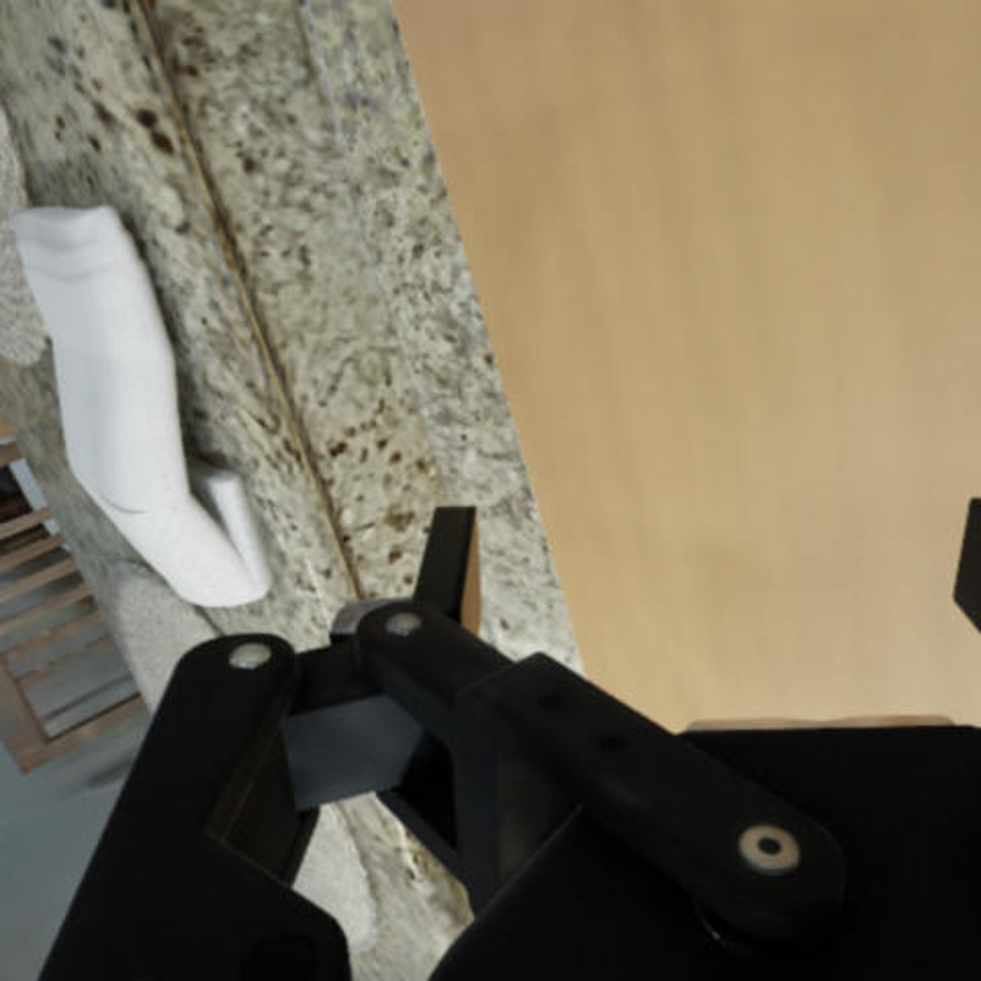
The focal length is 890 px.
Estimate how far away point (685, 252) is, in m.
0.319
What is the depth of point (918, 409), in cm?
28.3
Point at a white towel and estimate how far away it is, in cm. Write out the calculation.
Position in the image: (111, 446)
Endpoints: (37, 206), (215, 606)
Size in pixels = sqrt((215 - 37)^2 + (606 - 206)^2) = 438 px
Real size: about 22.9 cm
Distance = focal length * real size / size in pixels = 890 * 22.9 / 438 = 46.5 cm
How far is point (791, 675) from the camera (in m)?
0.373
